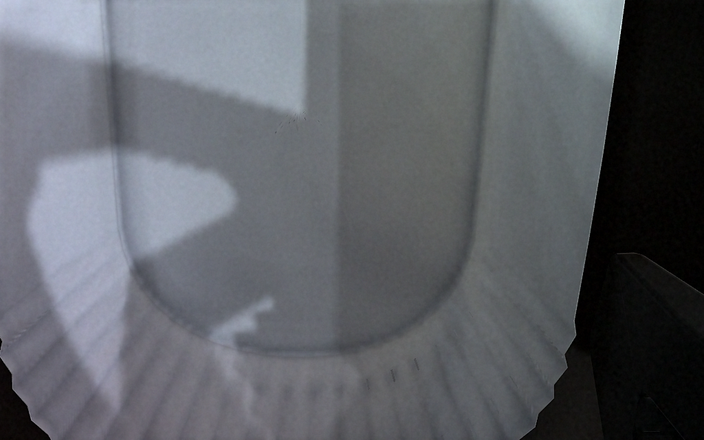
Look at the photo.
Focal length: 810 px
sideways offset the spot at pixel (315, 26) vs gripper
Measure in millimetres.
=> 2 mm to the right.
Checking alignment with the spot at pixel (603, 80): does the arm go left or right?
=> Right.
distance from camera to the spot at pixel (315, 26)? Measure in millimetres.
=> About 101 mm.
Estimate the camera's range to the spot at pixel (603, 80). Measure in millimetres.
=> About 78 mm.
